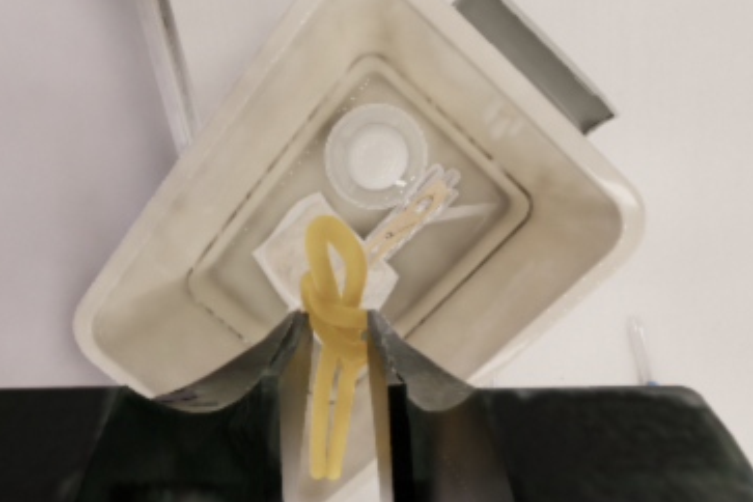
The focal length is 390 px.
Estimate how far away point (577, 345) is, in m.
0.37
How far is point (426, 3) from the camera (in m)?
0.18
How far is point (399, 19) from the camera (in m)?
0.21
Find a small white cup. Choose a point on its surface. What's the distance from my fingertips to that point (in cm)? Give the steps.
Where the fingertips would meet: at (337, 299), depth: about 13.8 cm
Small white cup: at (380, 162), depth: about 24.5 cm
Forward = object depth - fingertip depth = 24.5 - 13.8 = 10.7 cm
Right of the fingertips: about 2.4 cm
Down from the fingertips: about -7.5 cm
Distance = sqrt(forward^2 + right^2 + down^2) = sqrt(10.7^2 + 2.4^2 + (-7.5)^2) = 13.3 cm
